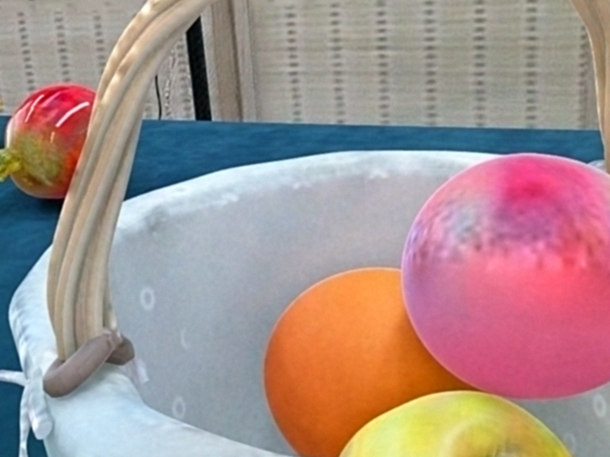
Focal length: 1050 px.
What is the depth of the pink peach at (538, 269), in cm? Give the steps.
Real span ≈ 6.8 cm
Edges: (538, 154), (538, 399)
Apparent span = 399 - 154 = 245 px
Depth = focal length * real span / apparent span = 1050 * 6.8 / 245 = 29.1 cm
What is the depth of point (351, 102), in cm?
137.2
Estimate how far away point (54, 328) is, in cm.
26.5
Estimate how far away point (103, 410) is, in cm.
24.4
